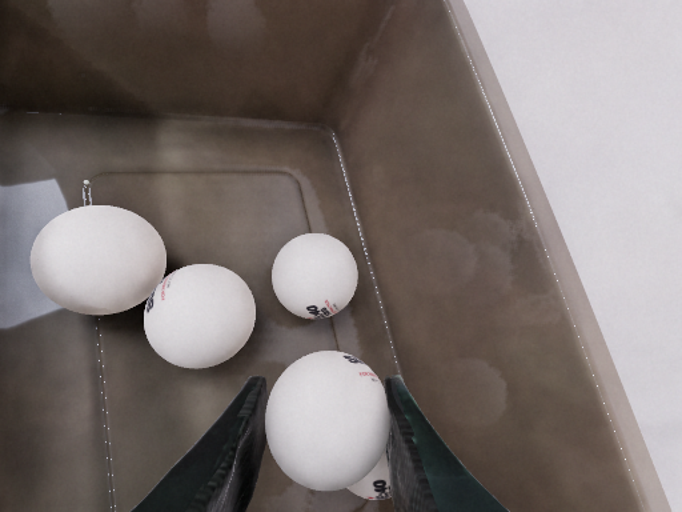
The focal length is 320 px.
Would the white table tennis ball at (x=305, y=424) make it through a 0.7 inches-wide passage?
No.
